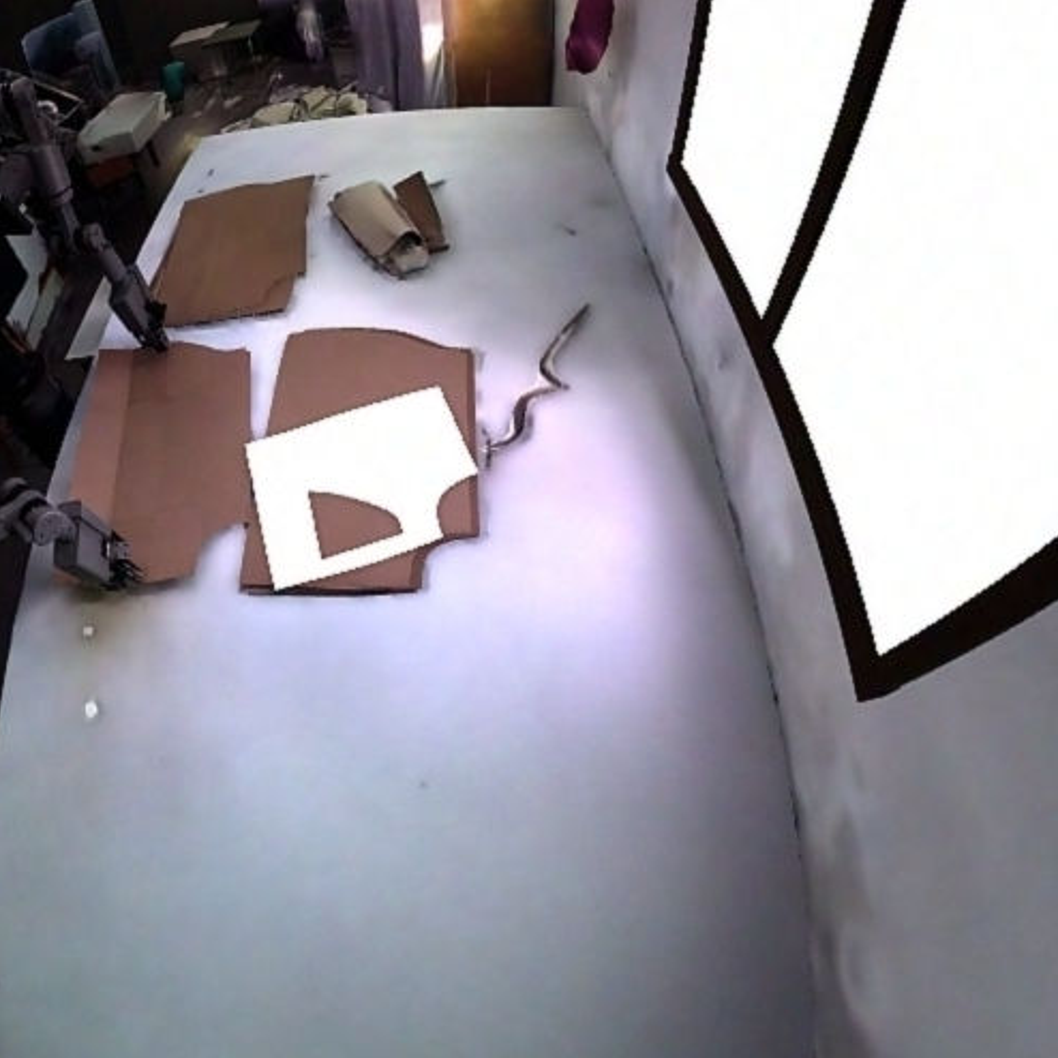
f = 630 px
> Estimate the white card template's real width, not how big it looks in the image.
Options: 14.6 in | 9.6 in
14.6 in
